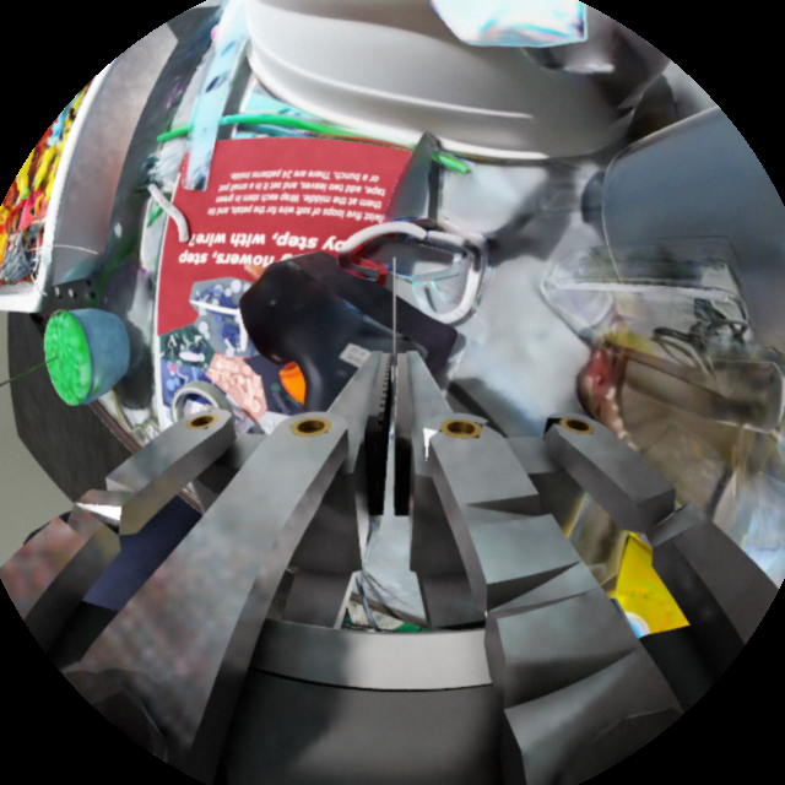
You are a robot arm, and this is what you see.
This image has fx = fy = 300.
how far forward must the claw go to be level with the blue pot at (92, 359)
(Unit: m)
0.020 meters.
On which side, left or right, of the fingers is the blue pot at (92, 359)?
Left.
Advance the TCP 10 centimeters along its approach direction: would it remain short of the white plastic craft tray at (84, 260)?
No.
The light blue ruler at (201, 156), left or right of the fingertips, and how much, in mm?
Left by 126 millimeters.
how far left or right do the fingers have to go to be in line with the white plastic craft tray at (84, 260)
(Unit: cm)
Left by 24.3 centimeters.
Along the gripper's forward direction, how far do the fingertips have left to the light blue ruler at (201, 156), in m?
0.058 meters.
